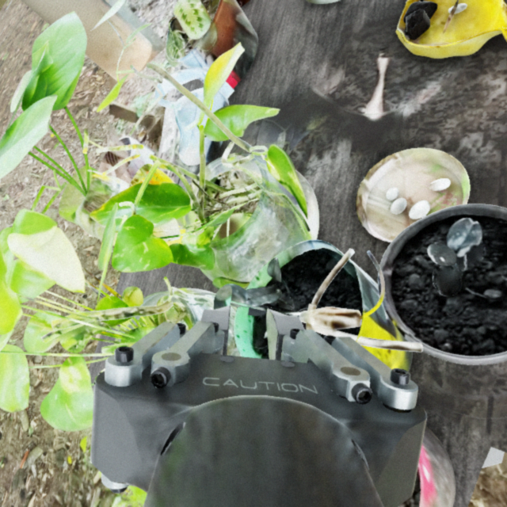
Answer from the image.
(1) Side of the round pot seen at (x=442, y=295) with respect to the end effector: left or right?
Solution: The round pot seen at (x=442, y=295)? right.
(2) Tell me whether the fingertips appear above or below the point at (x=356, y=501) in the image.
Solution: In the image, the fingertips are above the point at (x=356, y=501).
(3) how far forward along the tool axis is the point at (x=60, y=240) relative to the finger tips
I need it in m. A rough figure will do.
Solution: Roughly 0.14 m.
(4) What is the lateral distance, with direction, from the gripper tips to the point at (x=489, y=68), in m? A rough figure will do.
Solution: 0.27 m to the right, more or less.
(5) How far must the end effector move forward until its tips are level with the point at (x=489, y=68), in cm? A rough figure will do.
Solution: About 27 cm.
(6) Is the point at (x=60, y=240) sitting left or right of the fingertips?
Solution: Left, no doubt.
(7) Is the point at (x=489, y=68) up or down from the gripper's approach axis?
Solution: It's up.
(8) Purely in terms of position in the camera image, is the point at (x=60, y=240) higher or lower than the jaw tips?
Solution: In the camera image, the point at (x=60, y=240) appears higher than the jaw tips.
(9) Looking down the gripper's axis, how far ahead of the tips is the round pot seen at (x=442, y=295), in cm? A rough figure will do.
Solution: About 9 cm along the axis.
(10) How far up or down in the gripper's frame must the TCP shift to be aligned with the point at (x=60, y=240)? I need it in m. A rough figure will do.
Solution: You'd move 0.02 m up.
